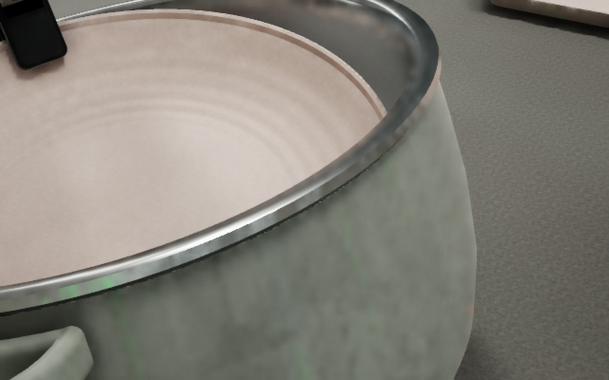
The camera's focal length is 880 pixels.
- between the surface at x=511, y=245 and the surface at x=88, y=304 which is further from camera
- I'd go with the surface at x=511, y=245.
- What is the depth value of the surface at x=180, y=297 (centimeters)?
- Roughly 21.7 centimetres from the viewpoint.
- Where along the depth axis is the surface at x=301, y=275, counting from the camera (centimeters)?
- 23.1 centimetres, roughly.
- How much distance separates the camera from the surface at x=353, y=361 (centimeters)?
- 24.7 centimetres.
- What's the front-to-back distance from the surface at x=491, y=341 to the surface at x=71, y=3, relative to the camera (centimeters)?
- Looks like 62.2 centimetres.
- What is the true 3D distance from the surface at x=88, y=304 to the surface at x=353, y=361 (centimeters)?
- About 7.7 centimetres apart.
